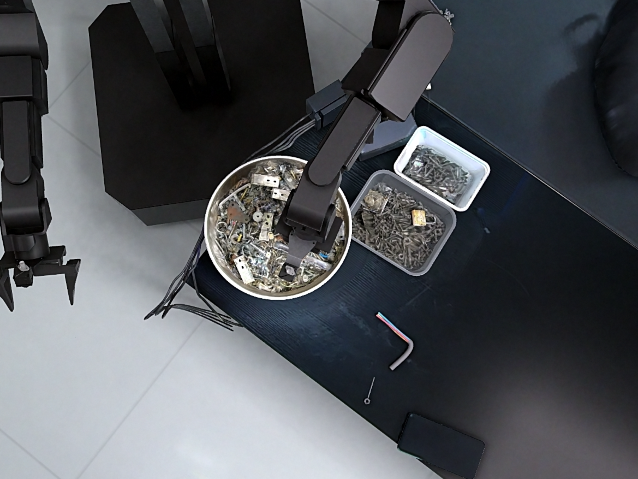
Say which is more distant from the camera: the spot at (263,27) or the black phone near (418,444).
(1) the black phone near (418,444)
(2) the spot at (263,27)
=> 2
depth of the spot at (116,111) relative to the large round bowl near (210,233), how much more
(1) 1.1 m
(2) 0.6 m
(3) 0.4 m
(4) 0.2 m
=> 2
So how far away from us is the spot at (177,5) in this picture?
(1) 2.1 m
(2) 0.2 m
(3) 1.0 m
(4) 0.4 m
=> 1
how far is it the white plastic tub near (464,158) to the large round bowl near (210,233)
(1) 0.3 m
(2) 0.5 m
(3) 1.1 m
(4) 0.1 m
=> 2
